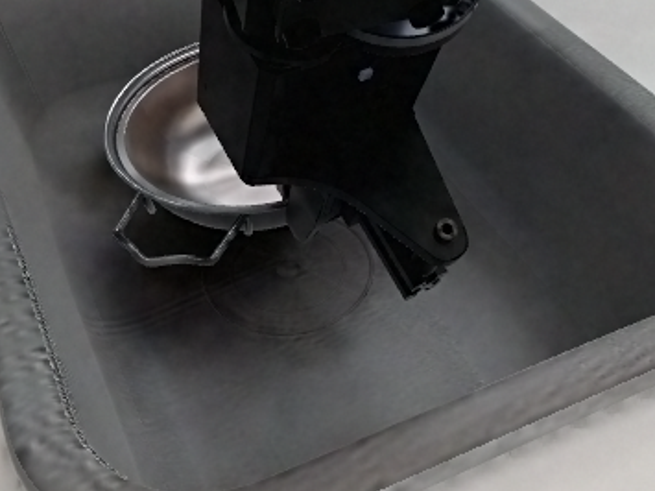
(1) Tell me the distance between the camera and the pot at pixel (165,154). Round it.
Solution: 31cm
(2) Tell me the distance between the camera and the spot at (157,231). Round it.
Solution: 30cm
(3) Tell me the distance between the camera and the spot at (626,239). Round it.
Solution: 24cm
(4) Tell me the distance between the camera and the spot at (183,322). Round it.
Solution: 27cm
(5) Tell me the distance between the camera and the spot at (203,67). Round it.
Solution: 19cm
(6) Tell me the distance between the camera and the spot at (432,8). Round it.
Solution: 15cm
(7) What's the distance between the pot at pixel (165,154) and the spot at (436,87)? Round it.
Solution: 10cm
